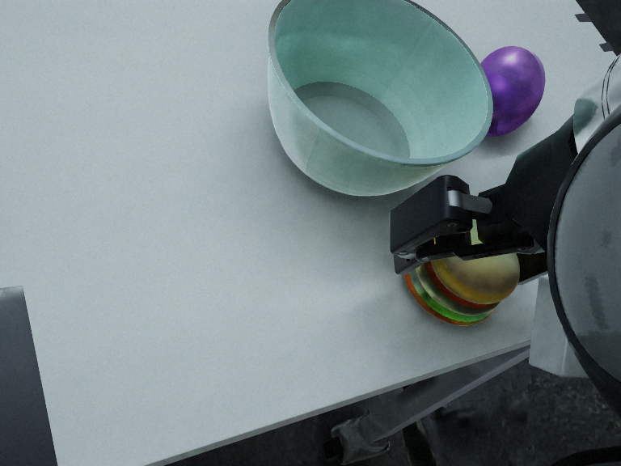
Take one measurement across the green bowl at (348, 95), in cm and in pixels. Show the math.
True size ≈ 15.8 cm
Edges: (268, 97), (492, 97)
Apparent size = 492 − 268 = 224 px
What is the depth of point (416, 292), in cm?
42.7
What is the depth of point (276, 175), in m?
0.451
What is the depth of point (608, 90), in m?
0.259
